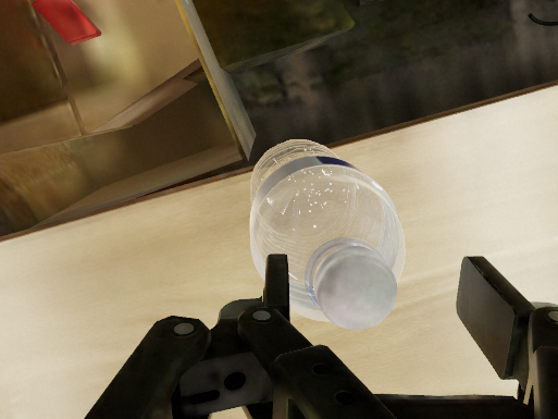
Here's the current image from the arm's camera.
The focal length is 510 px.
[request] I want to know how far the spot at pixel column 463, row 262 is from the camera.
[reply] roughly 167mm
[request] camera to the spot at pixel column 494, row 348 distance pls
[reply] roughly 145mm
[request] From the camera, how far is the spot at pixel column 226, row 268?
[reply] roughly 376mm
